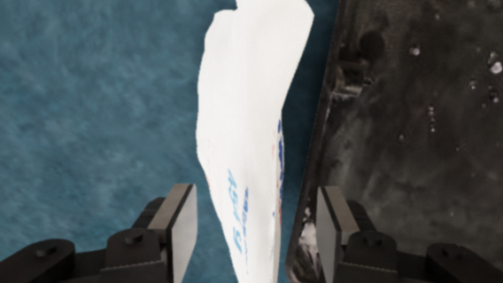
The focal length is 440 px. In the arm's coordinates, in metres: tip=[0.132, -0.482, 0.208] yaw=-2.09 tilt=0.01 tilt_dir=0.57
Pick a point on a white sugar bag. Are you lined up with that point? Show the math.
White sugar bag: pixel (234, 81)
Spot straight below the gripper: (264, 126)
Gap right in the image ≈ -0.011 m
Gap up in the image ≈ 0.041 m
Image right, in the arm's axes = (cos(yaw), sin(yaw)) = (cos(-2.09), sin(-2.09)) = (-0.496, -0.868)
Image up, in the arm's axes = (-sin(yaw), cos(yaw)) = (0.868, -0.496)
Move = gap right × image right + gap up × image up = -0.011 × (-0.496, -0.868) + 0.041 × (0.868, -0.496) = (0.041, -0.011) m
Target = tip + move = (0.132, -0.482) + (0.041, -0.011) = (0.173, -0.493) m
Length of the move = √(0.041² + (-0.011)²) = 0.042 m
Lined up (within 0.02 m)? 0.042 ≥ 0.02, so no
